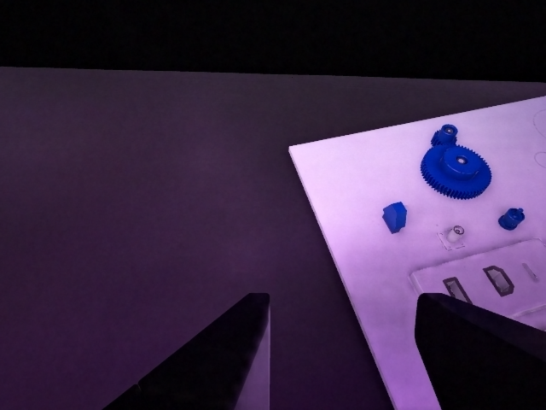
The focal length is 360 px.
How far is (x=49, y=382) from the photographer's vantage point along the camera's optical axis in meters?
0.245

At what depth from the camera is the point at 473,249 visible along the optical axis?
11.77 inches

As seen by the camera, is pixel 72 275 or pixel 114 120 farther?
pixel 114 120

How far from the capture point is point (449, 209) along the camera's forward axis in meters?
0.322

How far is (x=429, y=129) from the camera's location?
0.381 meters

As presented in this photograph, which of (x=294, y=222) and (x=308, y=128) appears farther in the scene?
(x=308, y=128)

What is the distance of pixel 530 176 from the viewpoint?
0.345m

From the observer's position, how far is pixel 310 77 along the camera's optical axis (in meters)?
0.442

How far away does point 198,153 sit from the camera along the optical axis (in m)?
0.367

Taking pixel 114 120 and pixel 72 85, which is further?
pixel 72 85

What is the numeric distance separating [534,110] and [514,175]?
111 millimetres

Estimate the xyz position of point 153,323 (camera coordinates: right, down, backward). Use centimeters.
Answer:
(-8.9, 8.9, -26.8)

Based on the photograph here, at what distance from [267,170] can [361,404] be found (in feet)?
0.701

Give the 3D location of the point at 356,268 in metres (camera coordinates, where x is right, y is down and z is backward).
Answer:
(0.067, 0.051, -0.288)

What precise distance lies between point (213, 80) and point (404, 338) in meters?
0.348

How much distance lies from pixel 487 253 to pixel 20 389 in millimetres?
356

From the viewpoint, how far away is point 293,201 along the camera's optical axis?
13.14 inches
